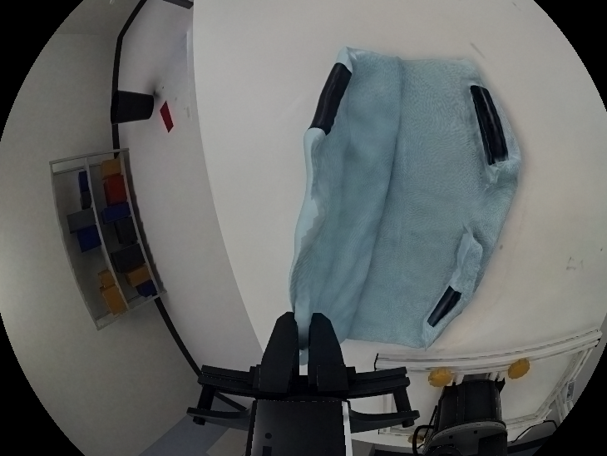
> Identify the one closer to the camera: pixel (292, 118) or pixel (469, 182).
pixel (469, 182)
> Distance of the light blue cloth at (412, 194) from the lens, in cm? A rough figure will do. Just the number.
17
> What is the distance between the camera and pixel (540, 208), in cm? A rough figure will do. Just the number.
12
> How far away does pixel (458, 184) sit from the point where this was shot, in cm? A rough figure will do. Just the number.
15
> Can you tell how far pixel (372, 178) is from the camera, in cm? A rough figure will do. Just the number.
16
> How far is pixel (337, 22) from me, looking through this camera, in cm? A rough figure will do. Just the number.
15
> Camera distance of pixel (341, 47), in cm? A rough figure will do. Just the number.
16
